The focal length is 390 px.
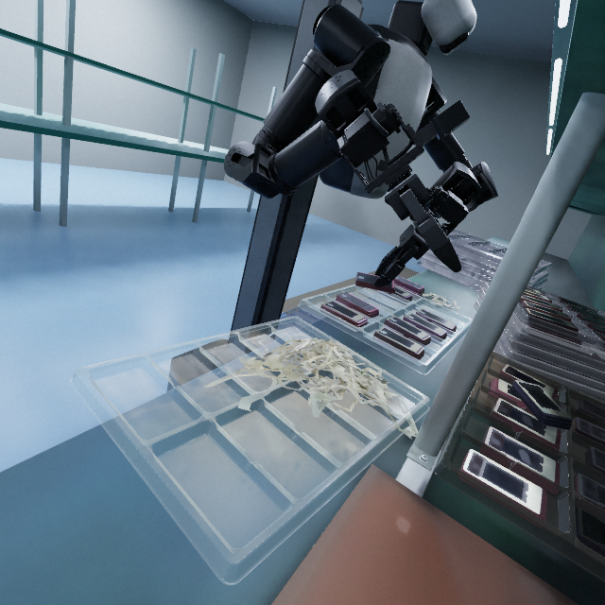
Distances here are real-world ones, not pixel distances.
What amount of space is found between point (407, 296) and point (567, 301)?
0.47 m

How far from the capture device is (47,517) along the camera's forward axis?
33.0cm

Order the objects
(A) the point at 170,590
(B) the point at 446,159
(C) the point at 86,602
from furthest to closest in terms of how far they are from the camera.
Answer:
1. (B) the point at 446,159
2. (A) the point at 170,590
3. (C) the point at 86,602

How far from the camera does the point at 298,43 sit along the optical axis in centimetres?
96.7

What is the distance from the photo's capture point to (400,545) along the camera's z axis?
15.22 inches

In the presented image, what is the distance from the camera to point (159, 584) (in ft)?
1.01

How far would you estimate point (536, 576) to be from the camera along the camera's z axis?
397mm

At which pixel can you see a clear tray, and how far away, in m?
[371,297], 1.077 m

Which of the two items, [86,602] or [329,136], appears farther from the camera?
[329,136]

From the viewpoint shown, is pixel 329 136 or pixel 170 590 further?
pixel 329 136

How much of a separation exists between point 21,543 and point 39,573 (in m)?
0.03

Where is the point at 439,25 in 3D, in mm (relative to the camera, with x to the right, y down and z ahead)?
(283, -573, 803)

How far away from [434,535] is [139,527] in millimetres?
295

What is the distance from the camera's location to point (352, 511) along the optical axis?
0.41m

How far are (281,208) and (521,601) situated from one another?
94.7cm

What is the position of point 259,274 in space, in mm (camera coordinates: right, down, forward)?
(-130, -84, 1173)

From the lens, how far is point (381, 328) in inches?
33.72

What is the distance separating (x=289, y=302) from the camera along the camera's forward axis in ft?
9.60
